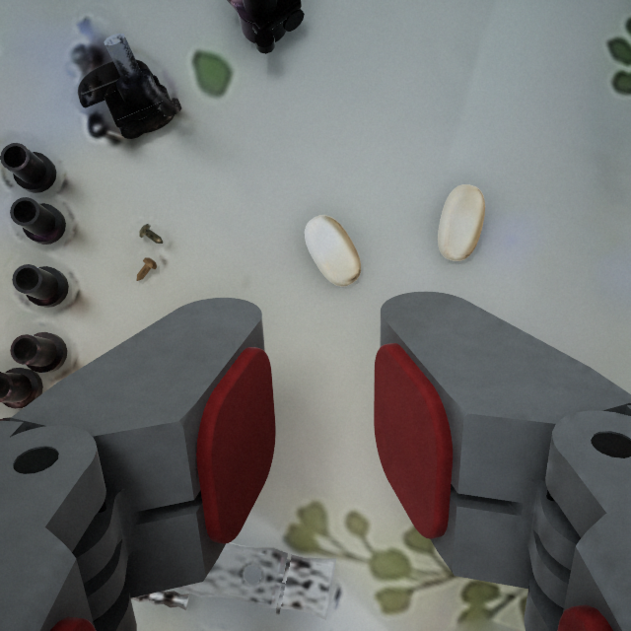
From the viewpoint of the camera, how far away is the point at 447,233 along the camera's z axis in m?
0.182

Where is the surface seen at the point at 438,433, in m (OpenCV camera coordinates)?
(0.020, 0.019, 0.105)

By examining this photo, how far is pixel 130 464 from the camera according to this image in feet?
0.332

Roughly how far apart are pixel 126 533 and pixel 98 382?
0.025 metres

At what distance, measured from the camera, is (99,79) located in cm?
19.0

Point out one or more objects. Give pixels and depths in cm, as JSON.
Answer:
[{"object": "black bushing", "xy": [53, 225], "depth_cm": 18.3}, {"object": "black tuning peg", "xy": [143, 111], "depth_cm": 18.1}, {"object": "silver tuner plate", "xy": [313, 597], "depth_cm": 17.4}]

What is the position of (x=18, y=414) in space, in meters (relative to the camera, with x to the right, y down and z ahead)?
(-0.047, 0.016, 0.103)

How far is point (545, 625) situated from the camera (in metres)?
0.098

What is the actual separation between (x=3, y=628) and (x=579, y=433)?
0.244 feet

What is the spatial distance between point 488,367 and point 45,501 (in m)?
0.071

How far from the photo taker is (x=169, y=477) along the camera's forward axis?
10.4cm

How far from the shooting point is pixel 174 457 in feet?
0.337

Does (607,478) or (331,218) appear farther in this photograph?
(331,218)

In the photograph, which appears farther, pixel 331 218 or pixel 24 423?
pixel 331 218

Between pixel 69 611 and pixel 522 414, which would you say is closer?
pixel 69 611

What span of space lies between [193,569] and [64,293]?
9.9 cm

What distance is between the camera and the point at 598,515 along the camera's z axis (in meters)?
0.080

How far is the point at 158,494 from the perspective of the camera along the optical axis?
105 mm
